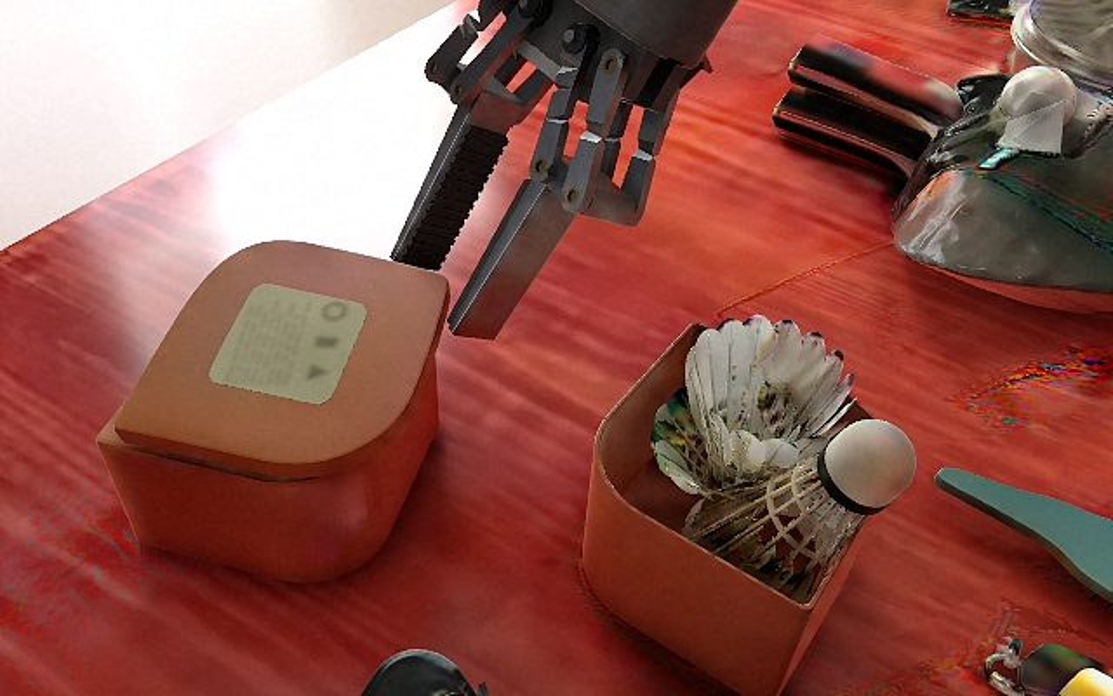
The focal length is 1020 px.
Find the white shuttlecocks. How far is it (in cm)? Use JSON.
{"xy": [776, 378], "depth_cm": 39.0}
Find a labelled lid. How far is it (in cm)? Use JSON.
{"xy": [273, 385], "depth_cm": 35.7}
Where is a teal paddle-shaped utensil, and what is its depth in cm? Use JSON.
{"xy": [1086, 538], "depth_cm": 39.9}
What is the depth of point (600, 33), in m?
0.336
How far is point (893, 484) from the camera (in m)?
0.314
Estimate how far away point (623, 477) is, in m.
0.414
